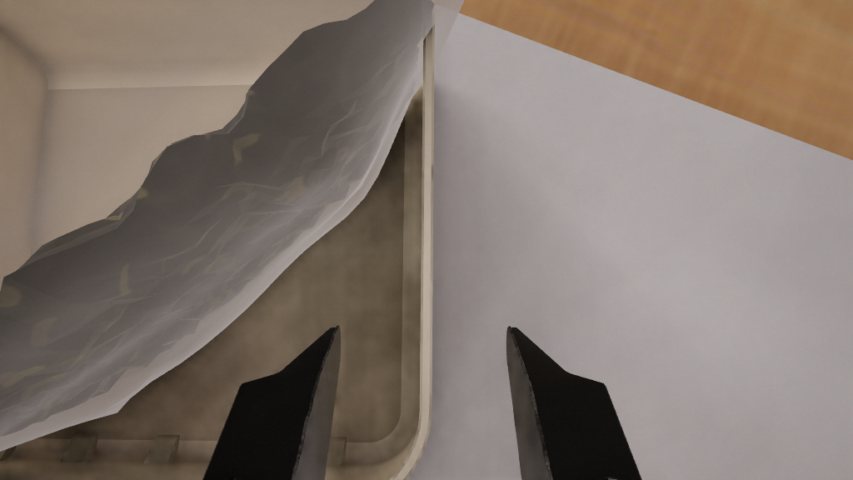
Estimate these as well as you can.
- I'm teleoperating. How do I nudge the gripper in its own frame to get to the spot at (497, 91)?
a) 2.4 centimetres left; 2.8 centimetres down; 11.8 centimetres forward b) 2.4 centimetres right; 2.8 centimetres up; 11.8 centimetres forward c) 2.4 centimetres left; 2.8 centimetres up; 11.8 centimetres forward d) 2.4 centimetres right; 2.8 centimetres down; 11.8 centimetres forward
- b
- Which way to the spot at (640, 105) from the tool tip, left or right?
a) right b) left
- a
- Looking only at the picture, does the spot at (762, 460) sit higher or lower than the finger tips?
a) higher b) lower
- b
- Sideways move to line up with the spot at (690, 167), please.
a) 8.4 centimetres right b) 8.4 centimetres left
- a
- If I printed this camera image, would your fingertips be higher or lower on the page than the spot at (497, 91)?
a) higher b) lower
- b
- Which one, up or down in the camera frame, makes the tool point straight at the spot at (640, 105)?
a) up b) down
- a
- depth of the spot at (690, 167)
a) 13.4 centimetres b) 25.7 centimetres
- b
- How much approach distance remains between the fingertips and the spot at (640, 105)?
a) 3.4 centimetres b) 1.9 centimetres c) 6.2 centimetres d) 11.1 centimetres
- d
